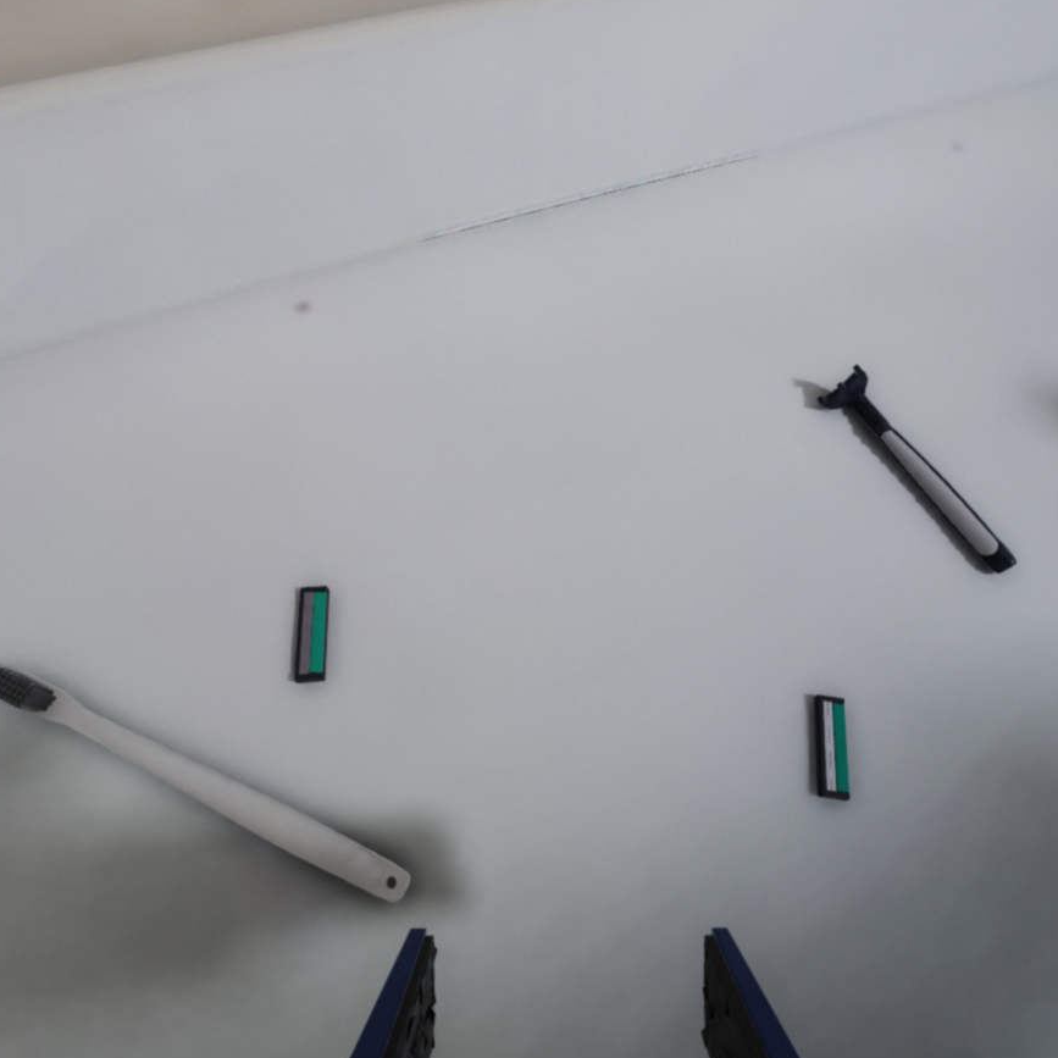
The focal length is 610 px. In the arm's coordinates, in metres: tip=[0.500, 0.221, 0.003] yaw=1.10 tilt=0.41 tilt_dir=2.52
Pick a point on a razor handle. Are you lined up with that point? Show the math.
Razor handle: at (968, 521)
Going straight down, the gripper lands at: (550, 937)
Offset right in the image ≈ 0.188 m
Offset up in the image ≈ 0.161 m
Image right, in the arm's axes = (cos(yaw), sin(yaw)) = (cos(1.10), sin(1.10)) = (0.454, 0.891)
Image up, in the arm's axes = (-sin(yaw), cos(yaw)) = (-0.891, 0.454)
Move = offset right × image right + offset up × image up = 0.188 × (0.454, 0.891) + 0.161 × (-0.891, 0.454) = (-0.058, 0.241) m
Target = tip + move = (0.500, 0.221) + (-0.058, 0.241) = (0.442, 0.462) m
Length of the move = √((-0.058)² + 0.241²) = 0.248 m
Lined up (within 0.02 m)? 0.248 ≥ 0.02, so no
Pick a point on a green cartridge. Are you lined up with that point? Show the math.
Green cartridge: at (830, 769)
Going straight down, the gripper lands at: (550, 937)
Offset right in the image ≈ 0.106 m
Offset up in the image ≈ 0.055 m
Image right, in the arm's axes = (cos(yaw), sin(yaw)) = (cos(1.10), sin(1.10)) = (0.454, 0.891)
Image up, in the arm's axes = (-sin(yaw), cos(yaw)) = (-0.891, 0.454)
Move = offset right × image right + offset up × image up = 0.106 × (0.454, 0.891) + 0.055 × (-0.891, 0.454) = (-0.001, 0.119) m
Target = tip + move = (0.500, 0.221) + (-0.001, 0.119) = (0.499, 0.340) m
Length of the move = √((-0.001)² + 0.119²) = 0.119 m
Lined up (within 0.02 m)? 0.119 ≥ 0.02, so no
